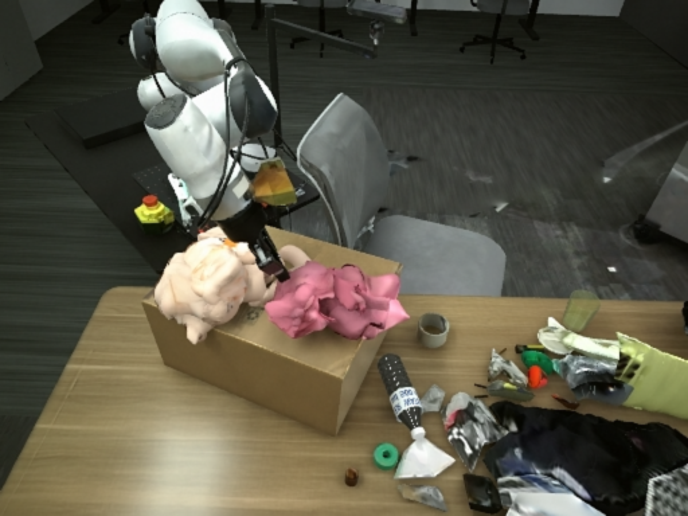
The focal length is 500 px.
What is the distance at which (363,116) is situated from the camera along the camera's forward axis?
1.62 meters

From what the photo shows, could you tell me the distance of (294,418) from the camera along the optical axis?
3.652 ft

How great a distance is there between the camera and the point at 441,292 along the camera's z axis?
5.359 ft

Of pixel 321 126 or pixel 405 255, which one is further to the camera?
pixel 405 255

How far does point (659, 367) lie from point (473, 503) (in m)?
0.50

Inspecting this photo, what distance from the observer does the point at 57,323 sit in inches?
87.64

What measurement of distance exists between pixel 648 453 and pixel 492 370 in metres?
0.35

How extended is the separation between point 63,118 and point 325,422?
5.411 feet

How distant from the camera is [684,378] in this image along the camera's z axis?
1064mm

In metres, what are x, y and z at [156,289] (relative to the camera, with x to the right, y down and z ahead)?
(-0.366, 0.062, 0.971)

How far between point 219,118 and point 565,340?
102.8cm

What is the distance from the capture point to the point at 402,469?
1037mm

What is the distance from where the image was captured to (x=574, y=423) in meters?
1.08

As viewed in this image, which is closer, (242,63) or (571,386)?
(242,63)

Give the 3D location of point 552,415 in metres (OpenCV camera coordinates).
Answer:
(0.465, 0.352, 1.107)

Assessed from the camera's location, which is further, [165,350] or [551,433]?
[165,350]

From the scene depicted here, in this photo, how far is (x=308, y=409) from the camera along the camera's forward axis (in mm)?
1052
